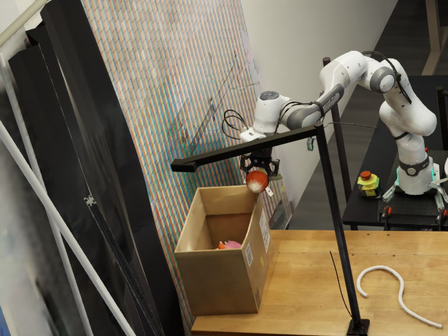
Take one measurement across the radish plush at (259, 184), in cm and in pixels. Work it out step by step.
Physical size ≈ 7.3 cm
Endpoints: (250, 190), (267, 180)
Size in the image = √((267 − 250)² + (190 − 180)²) = 20 px
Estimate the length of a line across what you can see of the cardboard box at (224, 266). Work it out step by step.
Physical size ≈ 50.3 cm
Endpoints: (221, 186), (226, 314)
Size in the image = √((226 − 221)² + (314 − 186)²) = 128 px
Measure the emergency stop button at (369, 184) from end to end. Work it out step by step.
Physical size ≈ 11.8 cm
Endpoints: (368, 170), (370, 198)
Size in the image = √((370 − 368)² + (198 − 170)²) = 28 px
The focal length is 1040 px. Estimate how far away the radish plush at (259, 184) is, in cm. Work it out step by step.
Distance from the camera = focal length × physical size / size in the image = 1040 × 7.3 / 20 = 379.6 cm
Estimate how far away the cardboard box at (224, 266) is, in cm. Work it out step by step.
Distance from the camera = focal length × physical size / size in the image = 1040 × 50.3 / 128 = 408.7 cm
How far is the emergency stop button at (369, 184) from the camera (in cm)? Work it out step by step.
Distance from the camera = focal length × physical size / size in the image = 1040 × 11.8 / 28 = 438.3 cm
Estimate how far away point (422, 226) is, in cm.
419.4
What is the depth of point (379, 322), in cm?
369.7
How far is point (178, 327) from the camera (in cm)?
411.1
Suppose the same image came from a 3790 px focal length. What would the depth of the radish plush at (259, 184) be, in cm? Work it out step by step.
Distance from the camera = focal length × physical size / size in the image = 3790 × 7.3 / 20 = 1383.3 cm
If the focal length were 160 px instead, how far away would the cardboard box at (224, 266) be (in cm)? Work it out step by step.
Distance from the camera = focal length × physical size / size in the image = 160 × 50.3 / 128 = 62.9 cm
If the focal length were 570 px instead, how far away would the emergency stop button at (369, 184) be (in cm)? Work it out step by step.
Distance from the camera = focal length × physical size / size in the image = 570 × 11.8 / 28 = 240.2 cm
